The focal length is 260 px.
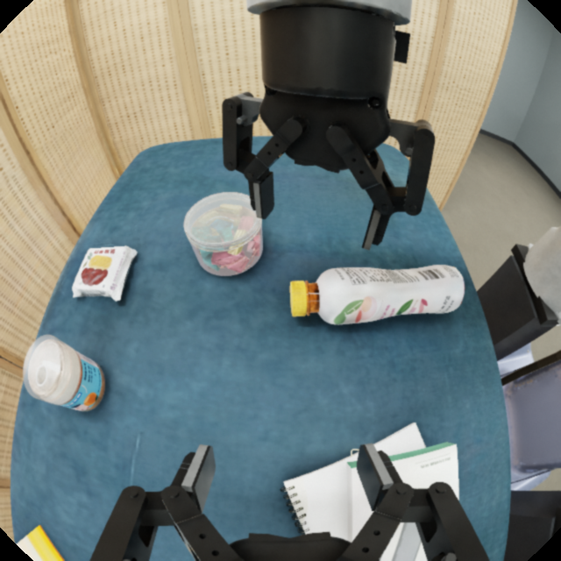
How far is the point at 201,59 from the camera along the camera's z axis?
660 millimetres

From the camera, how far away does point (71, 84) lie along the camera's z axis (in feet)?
1.69

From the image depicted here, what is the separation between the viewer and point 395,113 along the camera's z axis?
882 mm

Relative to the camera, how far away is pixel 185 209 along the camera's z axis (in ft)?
1.37

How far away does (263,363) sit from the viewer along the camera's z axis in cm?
27.4

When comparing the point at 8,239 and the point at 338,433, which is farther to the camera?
the point at 8,239

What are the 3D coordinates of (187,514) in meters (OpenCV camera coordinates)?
(-0.038, 0.094, 0.068)

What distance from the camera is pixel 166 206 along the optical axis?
425 millimetres

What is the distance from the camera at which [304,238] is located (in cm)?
37.5

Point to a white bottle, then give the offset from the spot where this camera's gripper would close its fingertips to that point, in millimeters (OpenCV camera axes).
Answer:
(364, 287), offset (84, -96, 130)

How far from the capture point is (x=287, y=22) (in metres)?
0.07

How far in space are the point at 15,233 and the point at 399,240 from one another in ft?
3.06

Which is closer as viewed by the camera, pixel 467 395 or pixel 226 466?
pixel 226 466

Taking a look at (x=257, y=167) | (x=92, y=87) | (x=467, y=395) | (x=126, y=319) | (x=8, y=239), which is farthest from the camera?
(x=92, y=87)

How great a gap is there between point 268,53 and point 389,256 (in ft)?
1.06

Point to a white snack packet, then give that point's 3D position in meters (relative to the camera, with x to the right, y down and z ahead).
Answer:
(98, 276), at (-0.266, -0.006, 0.312)

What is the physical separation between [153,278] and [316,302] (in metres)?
0.23

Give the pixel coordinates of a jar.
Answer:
(89,372)

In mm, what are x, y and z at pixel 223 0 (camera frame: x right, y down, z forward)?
(-191, -929, 471)

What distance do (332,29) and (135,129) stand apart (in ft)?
3.76
